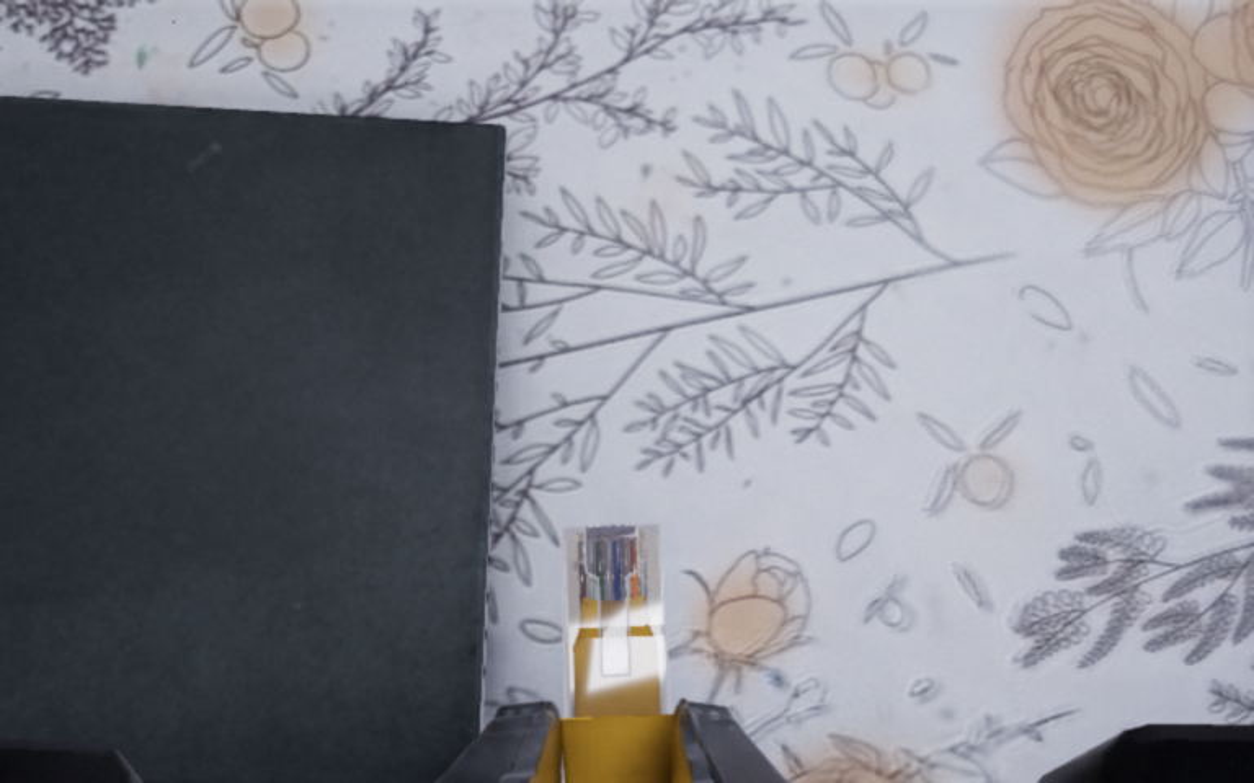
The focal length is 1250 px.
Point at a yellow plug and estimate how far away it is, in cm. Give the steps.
Location: (608, 566)
Endpoints: (563, 652), (667, 652)
Apparent size = 667 − 563 = 104 px
Actual size ≈ 1.2 cm
Distance from the camera = focal length × actual size / apparent size = 1250 × 1.2 / 104 = 14.4 cm
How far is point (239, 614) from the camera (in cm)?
17.5
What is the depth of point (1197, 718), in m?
0.211
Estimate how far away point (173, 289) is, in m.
0.183
